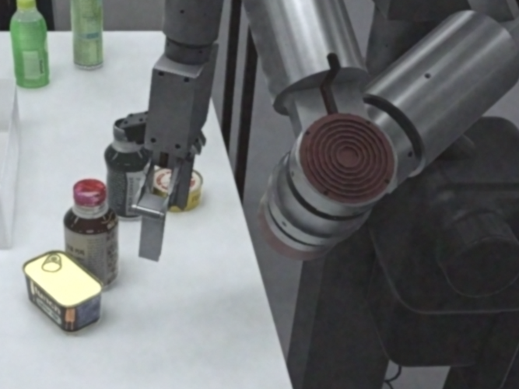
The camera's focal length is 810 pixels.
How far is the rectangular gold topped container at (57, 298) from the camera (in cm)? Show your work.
Physical size ≈ 11.1 cm
Edge pixels: (30, 259), (98, 321)
Size in the image = √((98 − 30)² + (321 − 259)²) = 92 px
Depth = focal length × physical size ÷ size in the image = 810 × 11.1 ÷ 92 = 97.7 cm
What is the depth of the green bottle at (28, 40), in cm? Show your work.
Physical size ≈ 13.6 cm
Edge pixels: (26, 9), (33, 89)
Size in the image = √((33 − 26)² + (89 − 9)²) = 80 px
Depth = focal length × physical size ÷ size in the image = 810 × 13.6 ÷ 80 = 137.7 cm
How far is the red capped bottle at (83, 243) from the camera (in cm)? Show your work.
Physical size ≈ 6.5 cm
Edge pixels: (63, 244), (118, 243)
Size in the image = √((118 − 63)² + (244 − 243)²) = 55 px
Depth = focal length × physical size ÷ size in the image = 810 × 6.5 ÷ 55 = 95.7 cm
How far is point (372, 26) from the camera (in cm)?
119.4
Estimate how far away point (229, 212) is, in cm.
114.1
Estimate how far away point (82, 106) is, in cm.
137.5
